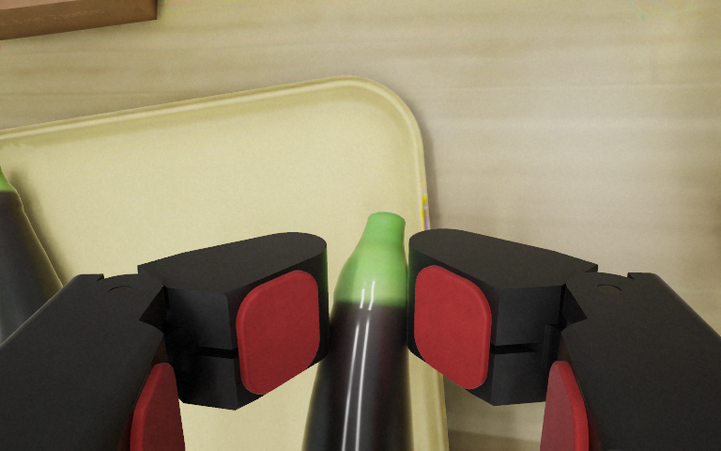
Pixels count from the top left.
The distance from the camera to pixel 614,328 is 128 mm.
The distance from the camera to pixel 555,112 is 310 mm.
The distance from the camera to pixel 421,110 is 328 mm.
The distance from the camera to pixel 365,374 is 184 mm.
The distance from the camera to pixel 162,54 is 373 mm.
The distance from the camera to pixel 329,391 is 186 mm.
